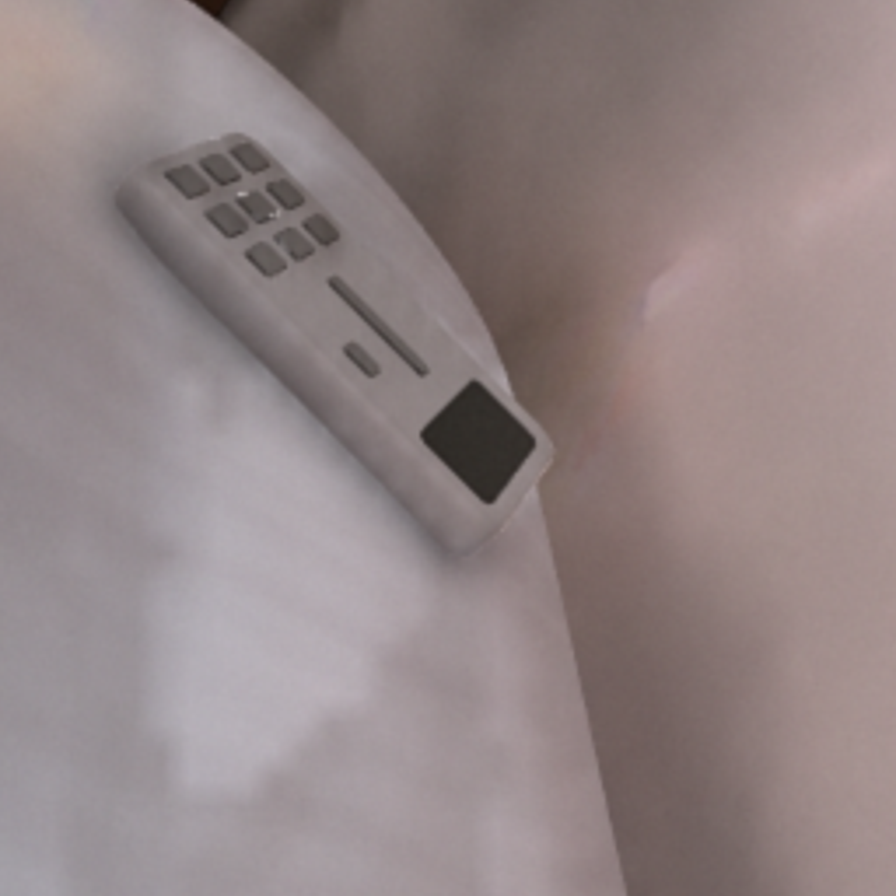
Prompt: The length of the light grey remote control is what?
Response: about 149 millimetres

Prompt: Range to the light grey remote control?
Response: about 356 millimetres

